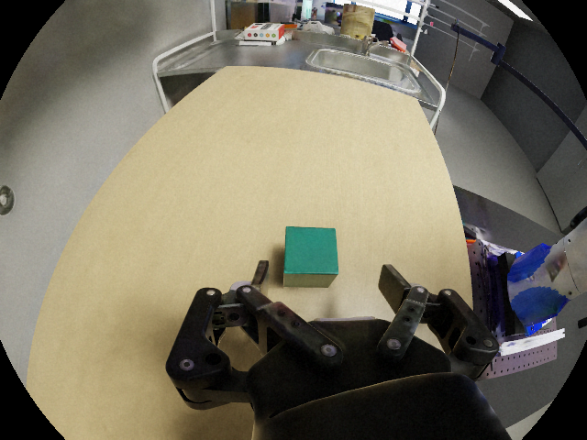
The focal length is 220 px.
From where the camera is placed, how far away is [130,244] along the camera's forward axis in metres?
0.244

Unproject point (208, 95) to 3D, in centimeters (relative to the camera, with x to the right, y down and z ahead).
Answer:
(-21.6, -31.7, 46.6)

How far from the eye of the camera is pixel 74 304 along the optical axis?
18.3 centimetres

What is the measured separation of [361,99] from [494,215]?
1.610 ft

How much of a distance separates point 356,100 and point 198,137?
0.386 m

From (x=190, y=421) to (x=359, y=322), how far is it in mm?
220

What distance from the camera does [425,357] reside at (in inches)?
2.51

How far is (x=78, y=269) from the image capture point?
8.35 inches

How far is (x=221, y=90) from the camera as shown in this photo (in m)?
0.482

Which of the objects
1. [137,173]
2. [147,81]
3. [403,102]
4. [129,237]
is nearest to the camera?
[129,237]

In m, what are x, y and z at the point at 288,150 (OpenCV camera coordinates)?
(-0.008, -0.115, 0.351)

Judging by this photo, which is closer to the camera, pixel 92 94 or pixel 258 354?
pixel 258 354

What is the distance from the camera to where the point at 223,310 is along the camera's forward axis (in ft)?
0.333

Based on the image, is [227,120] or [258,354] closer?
[258,354]

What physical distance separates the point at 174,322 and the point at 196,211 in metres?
0.149

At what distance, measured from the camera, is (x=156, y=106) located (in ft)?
2.471

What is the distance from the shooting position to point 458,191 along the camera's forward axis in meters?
0.457
